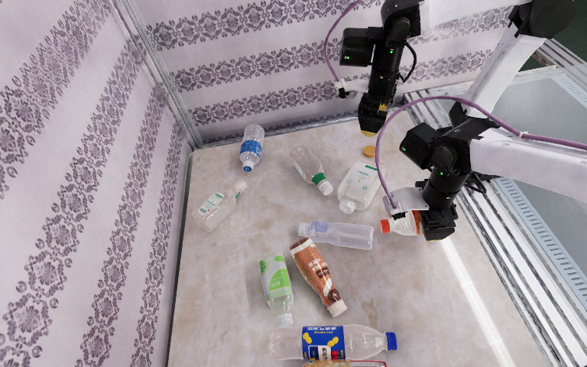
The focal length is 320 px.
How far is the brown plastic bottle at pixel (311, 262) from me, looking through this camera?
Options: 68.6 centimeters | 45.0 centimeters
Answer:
68.6 centimeters
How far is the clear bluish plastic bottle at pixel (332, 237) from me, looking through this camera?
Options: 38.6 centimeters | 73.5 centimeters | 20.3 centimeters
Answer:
73.5 centimeters
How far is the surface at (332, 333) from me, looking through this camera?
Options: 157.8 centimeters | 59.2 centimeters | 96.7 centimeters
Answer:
59.2 centimeters
